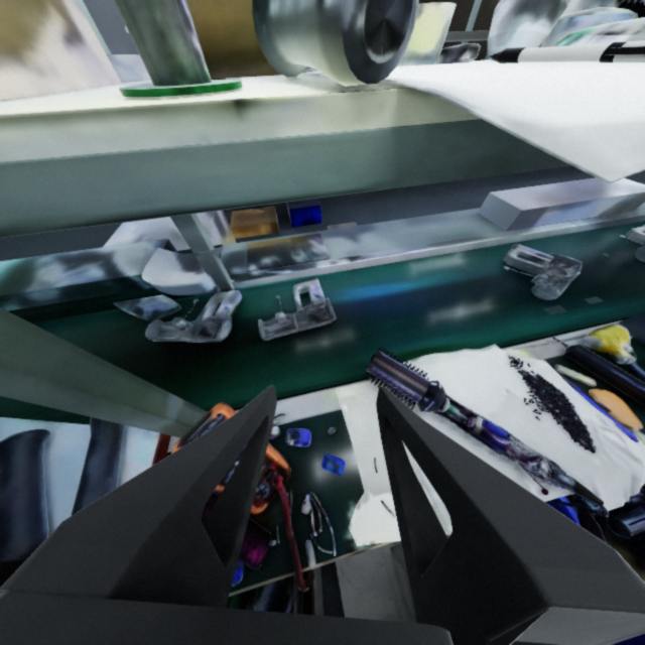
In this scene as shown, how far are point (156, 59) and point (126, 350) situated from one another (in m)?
0.713

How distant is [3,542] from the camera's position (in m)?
0.267

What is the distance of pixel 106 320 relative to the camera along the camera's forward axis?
64.3cm

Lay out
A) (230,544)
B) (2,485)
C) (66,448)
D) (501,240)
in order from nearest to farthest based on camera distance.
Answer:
(230,544) < (2,485) < (66,448) < (501,240)

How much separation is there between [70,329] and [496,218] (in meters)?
1.707

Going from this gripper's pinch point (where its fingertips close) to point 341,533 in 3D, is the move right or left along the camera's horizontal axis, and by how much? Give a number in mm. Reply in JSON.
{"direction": "right", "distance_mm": 29}

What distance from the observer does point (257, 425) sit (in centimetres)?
8.2

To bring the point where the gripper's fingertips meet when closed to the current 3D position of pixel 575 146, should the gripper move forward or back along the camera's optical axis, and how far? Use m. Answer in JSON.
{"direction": "back", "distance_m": 0.040}

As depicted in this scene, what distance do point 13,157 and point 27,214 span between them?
0.034m

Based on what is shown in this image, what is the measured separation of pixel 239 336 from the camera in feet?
1.942

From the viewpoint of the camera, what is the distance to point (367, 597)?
58.0 centimetres

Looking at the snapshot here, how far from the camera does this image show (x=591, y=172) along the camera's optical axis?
71 mm

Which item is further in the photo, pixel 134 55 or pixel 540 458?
pixel 540 458

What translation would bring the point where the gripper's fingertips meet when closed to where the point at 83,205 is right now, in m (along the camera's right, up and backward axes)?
(-0.156, 0.116, -0.014)

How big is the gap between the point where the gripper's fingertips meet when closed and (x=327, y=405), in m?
0.358

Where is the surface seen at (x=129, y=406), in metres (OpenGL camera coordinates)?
(-0.248, -0.108, -0.245)

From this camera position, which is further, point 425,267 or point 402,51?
point 425,267

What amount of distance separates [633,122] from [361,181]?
0.119 m

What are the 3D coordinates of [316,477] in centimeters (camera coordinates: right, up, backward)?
(-1.0, -29.3, -36.0)

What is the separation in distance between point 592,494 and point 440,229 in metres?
0.893

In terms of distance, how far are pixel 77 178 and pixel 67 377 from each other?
0.621ft

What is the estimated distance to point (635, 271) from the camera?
709 mm

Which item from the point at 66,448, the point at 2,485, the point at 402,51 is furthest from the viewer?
the point at 66,448

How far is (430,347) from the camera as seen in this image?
0.550 metres

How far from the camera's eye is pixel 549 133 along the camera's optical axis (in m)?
0.069

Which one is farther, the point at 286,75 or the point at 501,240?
the point at 501,240

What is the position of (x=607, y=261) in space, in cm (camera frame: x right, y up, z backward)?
(111.6, 23.9, -74.7)
